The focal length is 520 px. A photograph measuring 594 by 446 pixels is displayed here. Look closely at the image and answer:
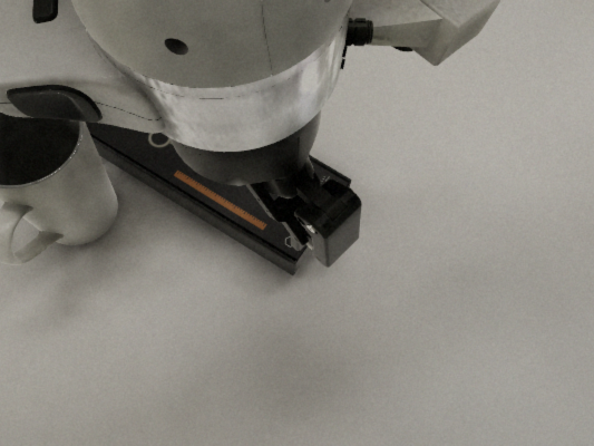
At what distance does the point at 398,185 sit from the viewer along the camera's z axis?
0.51m

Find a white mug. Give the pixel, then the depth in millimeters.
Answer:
[71,188], 378 millimeters

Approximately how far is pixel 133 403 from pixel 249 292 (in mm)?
128

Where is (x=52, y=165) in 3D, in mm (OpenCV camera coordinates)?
(-214, -50, 460)

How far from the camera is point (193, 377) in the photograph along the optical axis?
42.9 centimetres

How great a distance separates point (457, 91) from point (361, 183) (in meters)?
0.16

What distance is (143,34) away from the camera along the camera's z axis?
5.29 inches

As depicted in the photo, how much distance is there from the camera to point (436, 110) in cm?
54.7

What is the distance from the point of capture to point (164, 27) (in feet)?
0.43

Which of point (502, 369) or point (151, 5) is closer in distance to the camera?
point (151, 5)

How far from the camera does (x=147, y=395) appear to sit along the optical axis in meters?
0.42

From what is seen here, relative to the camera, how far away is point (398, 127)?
53.6cm

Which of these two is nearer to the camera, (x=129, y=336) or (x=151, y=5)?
(x=151, y=5)

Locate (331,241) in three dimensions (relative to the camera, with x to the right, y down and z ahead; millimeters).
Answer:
(18, 9, 266)

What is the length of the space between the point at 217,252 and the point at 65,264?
0.13m

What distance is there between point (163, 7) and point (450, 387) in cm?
40.3

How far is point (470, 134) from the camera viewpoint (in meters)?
0.54

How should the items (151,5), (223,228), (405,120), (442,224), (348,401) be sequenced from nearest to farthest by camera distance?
(151,5), (348,401), (223,228), (442,224), (405,120)
